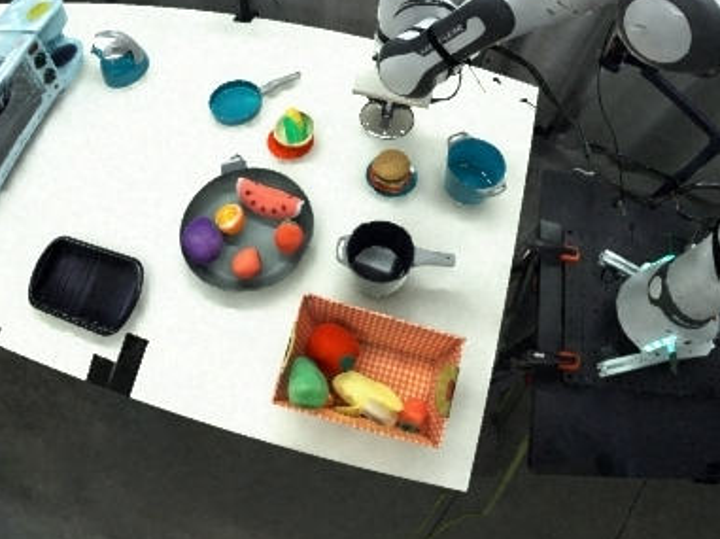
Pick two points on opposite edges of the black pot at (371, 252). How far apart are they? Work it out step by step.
True size ~ 11.2 cm
Opposite edges: (380, 221), (404, 277)
Size in the image = sqrt((404 - 380)**2 + (277 - 221)**2) = 61 px
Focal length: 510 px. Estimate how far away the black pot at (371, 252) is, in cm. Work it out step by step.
Distance from the camera = focal length * true size / size in the image = 510 * 11.2 / 61 = 93.6 cm
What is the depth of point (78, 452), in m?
1.381
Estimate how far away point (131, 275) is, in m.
0.828
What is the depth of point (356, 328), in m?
0.823
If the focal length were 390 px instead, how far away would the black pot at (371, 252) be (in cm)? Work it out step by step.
Distance from the camera = focal length * true size / size in the image = 390 * 11.2 / 61 = 71.6 cm
